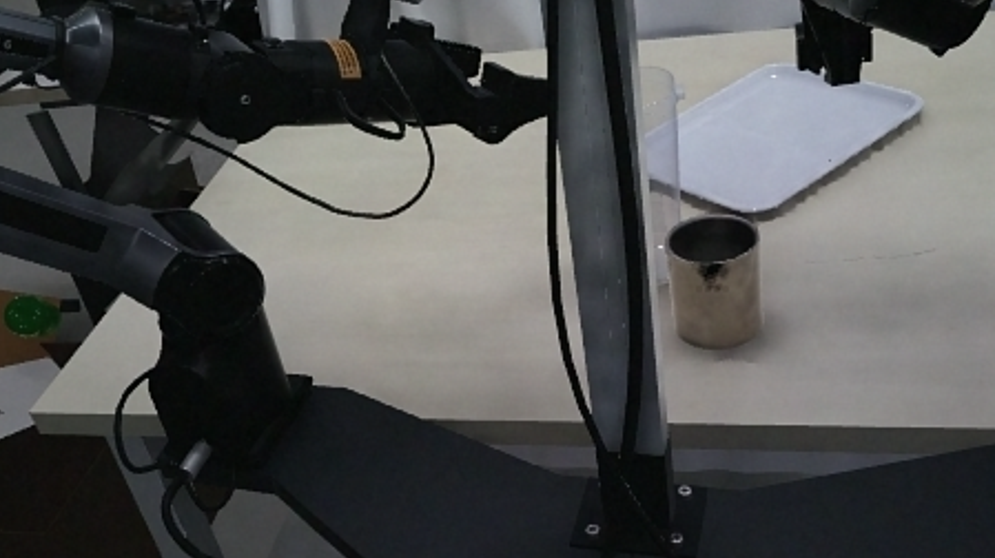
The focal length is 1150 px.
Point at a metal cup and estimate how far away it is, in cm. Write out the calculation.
Pixel: (725, 246)
Endpoints: (711, 215), (718, 349)
Size in pixels = sqrt((718 - 711)**2 + (349 - 215)**2) = 134 px
Actual size ~ 10.5 cm
Depth = focal length * actual size / size in pixels = 1150 * 10.5 / 134 = 90.1 cm
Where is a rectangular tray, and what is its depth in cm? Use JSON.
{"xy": [770, 142], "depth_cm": 111.9}
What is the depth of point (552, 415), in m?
0.851
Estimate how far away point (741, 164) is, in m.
1.094
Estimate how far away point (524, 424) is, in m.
0.854
